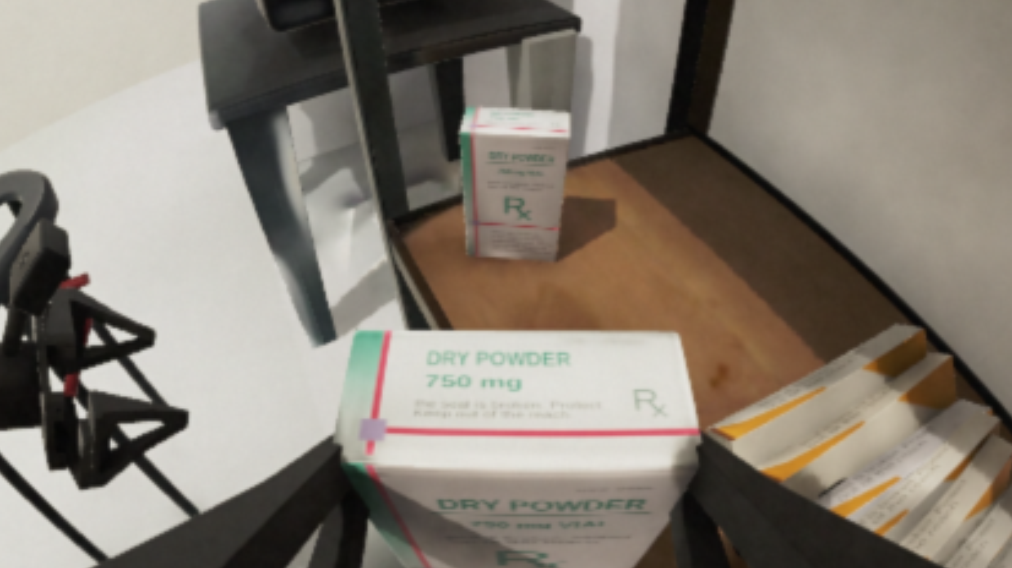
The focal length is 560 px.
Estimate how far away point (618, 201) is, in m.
0.458
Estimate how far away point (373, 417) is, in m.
0.099
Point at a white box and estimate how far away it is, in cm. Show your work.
Position in the image: (498, 175)
Opposite edges: (463, 180), (563, 187)
Size in pixels = sqrt((563 - 463)**2 + (187 - 180)**2) = 100 px
Real size ~ 6.6 cm
Distance from the camera = focal length * real size / size in pixels = 560 * 6.6 / 100 = 37.0 cm
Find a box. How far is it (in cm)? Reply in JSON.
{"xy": [927, 485], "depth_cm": 19.9}
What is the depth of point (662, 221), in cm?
44.2
